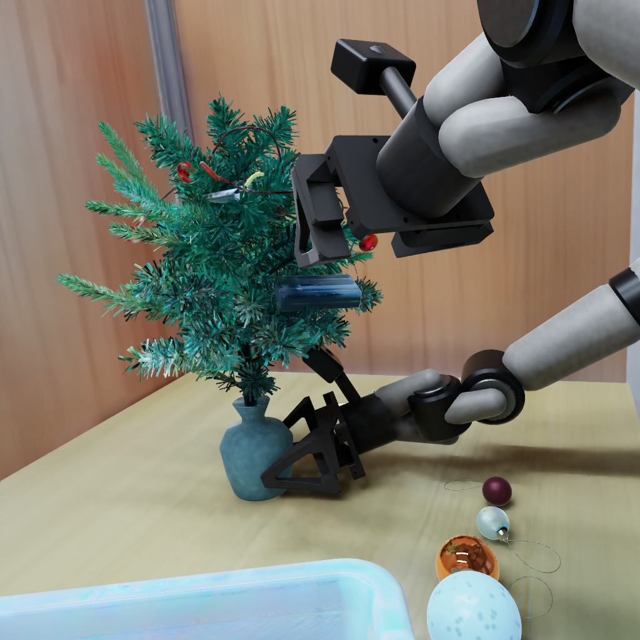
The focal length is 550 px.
Query: When you look at this picture and think about how far things are from the camera, which would you say is nearer, the spot at x=128, y=637 or the small pearly ball ornament at x=493, y=525?
Result: The spot at x=128, y=637
Query: The spot at x=518, y=39 vs the spot at x=487, y=362: is the first one nearer the camera? Reply YES or NO.
Result: YES
Query: Need depth of the burgundy ball ornament at x=499, y=489 from the camera. Measure in millimetres.
Result: 520 mm
Query: depth of the spot at x=321, y=353
Measure in millimetres.
Result: 566 mm
Query: Which has the larger distance to the camera, the spot at x=601, y=75 or the spot at x=356, y=639?
Result: The spot at x=356, y=639
Query: Any idea how far the spot at x=539, y=334 is from the spot at x=356, y=639 (millimetres)?
Result: 352 mm
Query: Distance of the small pearly ball ornament at x=493, y=525 relative to the burgundy ball ornament at x=499, y=489 (millimetres)?
Result: 55 mm
Query: Report the point-to-point distance between the spot at x=128, y=637 and the spot at x=601, y=75. Measure in millimetres.
Result: 368 mm
